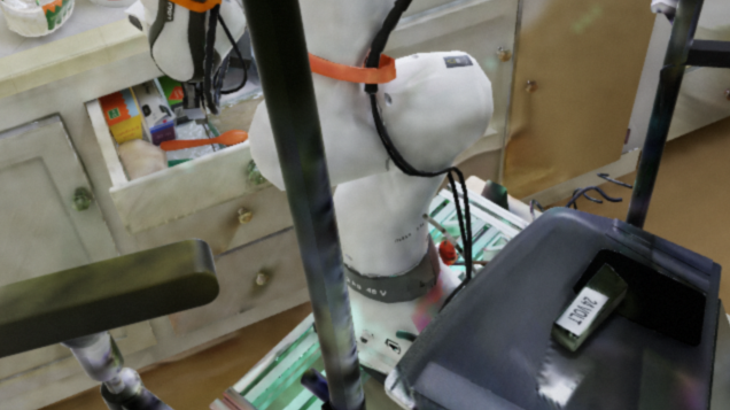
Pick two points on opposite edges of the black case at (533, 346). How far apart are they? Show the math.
Actual size ≈ 29.4 cm
Edge pixels: (419, 335), (711, 363)
Size in pixels = √((711 − 419)² + (363 − 335)²) = 293 px
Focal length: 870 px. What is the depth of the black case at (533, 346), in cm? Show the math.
Distance = focal length × actual size / size in pixels = 870 × 29.4 / 293 = 87.3 cm
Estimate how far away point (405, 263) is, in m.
1.001
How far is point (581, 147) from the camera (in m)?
2.127
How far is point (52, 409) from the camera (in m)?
2.021
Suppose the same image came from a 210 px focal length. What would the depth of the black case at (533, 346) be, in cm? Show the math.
Distance = focal length × actual size / size in pixels = 210 × 29.4 / 293 = 21.1 cm
